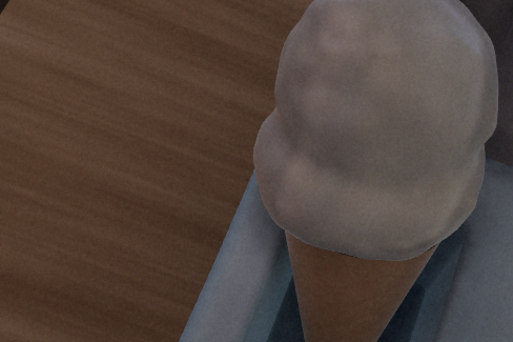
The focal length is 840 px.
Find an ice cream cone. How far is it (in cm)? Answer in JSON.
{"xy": [404, 83], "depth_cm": 12.7}
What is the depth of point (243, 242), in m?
0.17
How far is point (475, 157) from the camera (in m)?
0.14
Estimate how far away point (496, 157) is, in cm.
17.9
